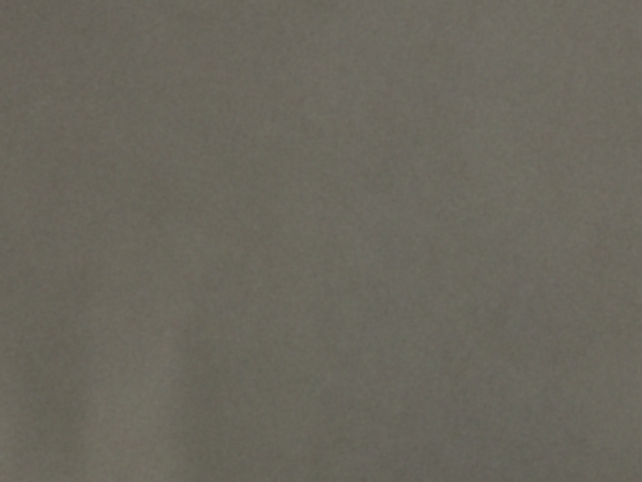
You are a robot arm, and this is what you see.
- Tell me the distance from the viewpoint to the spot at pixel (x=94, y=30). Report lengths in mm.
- 169 mm
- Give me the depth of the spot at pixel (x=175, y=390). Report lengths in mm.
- 169 mm
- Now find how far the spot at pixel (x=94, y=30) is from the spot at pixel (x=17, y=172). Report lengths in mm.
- 15 mm
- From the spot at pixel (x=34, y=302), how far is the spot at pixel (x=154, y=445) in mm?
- 17 mm
